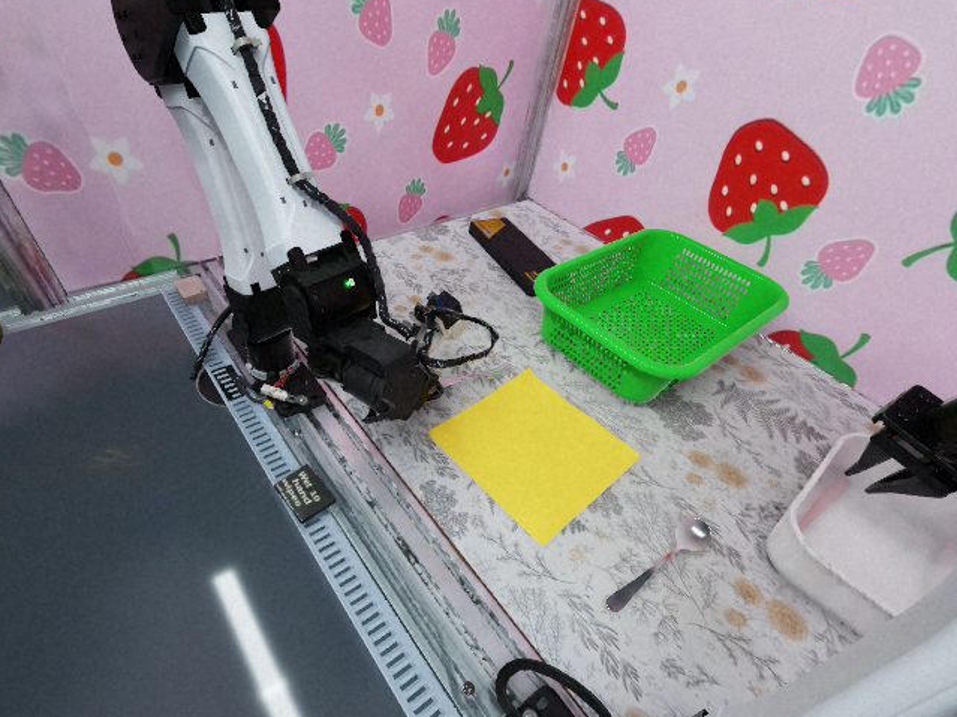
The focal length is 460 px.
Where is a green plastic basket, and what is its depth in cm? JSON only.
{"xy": [634, 373], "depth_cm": 61.6}
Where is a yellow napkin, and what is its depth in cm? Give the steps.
Position in the image: (512, 451)
Opposite edges: (486, 396), (591, 501)
Size in pixels = √((591 - 486)² + (501 - 396)²) = 148 px
Physical size ≈ 19.8 cm
Distance = focal length × physical size / size in pixels = 460 × 19.8 / 148 = 61.5 cm
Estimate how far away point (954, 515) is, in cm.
53.7
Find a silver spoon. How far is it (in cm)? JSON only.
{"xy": [698, 530], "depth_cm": 53.0}
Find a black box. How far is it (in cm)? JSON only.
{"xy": [526, 262], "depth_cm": 86.5}
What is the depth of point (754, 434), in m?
0.649
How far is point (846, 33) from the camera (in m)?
0.621
